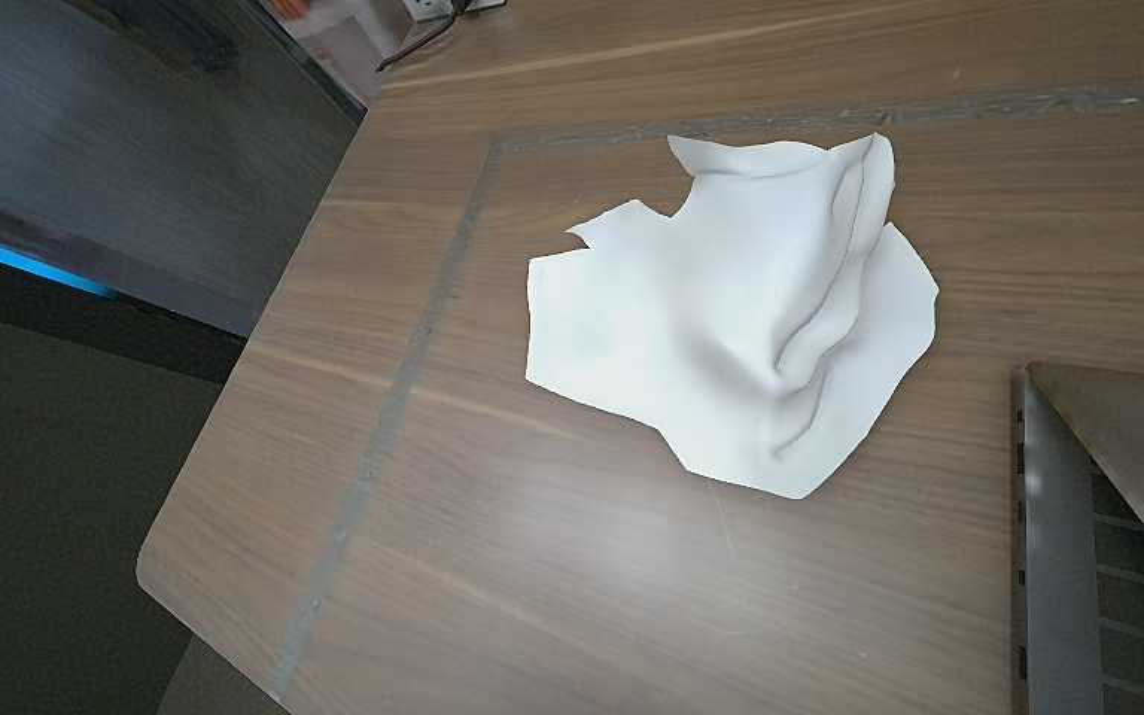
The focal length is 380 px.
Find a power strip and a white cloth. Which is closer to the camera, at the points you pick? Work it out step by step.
Power strip: pixel (447, 6), depth ~ 45.9 cm
White cloth: pixel (766, 285), depth ~ 16.7 cm
Compare the depths: 16.7 < 45.9
Closer to the camera: white cloth
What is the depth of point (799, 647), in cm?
17.8
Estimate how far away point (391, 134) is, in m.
0.431
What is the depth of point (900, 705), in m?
0.161
